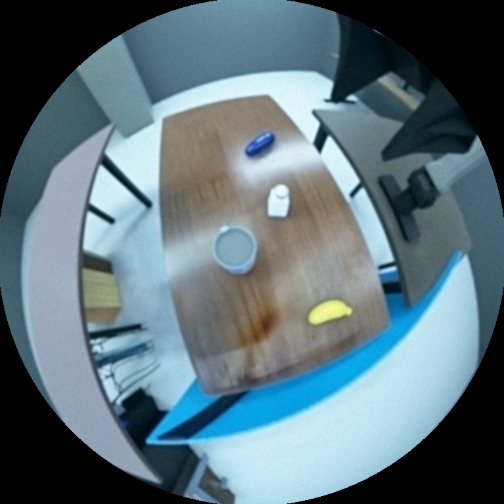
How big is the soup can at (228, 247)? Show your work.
Actual span ≈ 6.7 cm
Endpoints: (213, 247), (255, 247)
Span in the image = 255 - 213 = 42 px
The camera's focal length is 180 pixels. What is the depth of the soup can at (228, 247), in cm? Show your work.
Depth = focal length × actual span / span in the image = 180 × 6.7 / 42 = 28.7 cm
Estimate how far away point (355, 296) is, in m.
0.329
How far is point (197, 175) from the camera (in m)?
0.403
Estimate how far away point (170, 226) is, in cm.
37.1
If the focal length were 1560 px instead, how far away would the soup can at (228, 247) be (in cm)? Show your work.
Depth = focal length × actual span / span in the image = 1560 × 6.7 / 42 = 248.9 cm
